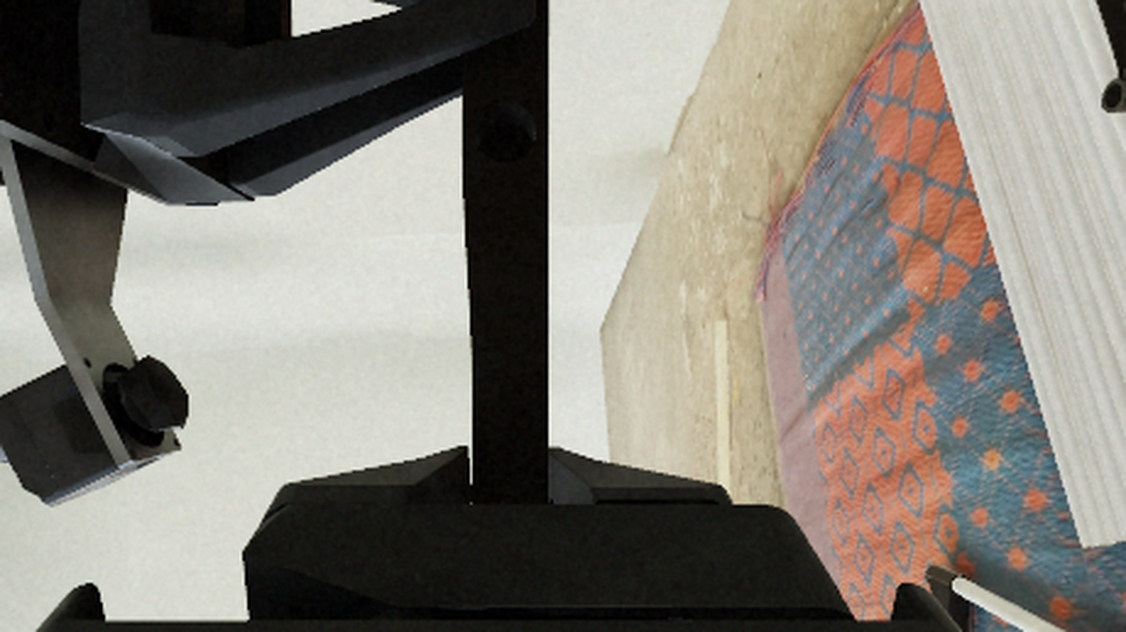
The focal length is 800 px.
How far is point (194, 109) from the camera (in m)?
0.14
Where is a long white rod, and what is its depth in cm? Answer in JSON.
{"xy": [1017, 260], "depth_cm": 60.0}
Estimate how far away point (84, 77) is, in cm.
14.4
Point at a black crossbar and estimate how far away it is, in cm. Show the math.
Pixel: (522, 86)
Endpoints: (465, 252), (547, 252)
Apparent size = 547 - 465 = 82 px
Real size ≈ 1.7 cm
Distance = focal length * real size / apparent size = 800 * 1.7 / 82 = 16.6 cm
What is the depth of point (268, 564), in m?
0.10
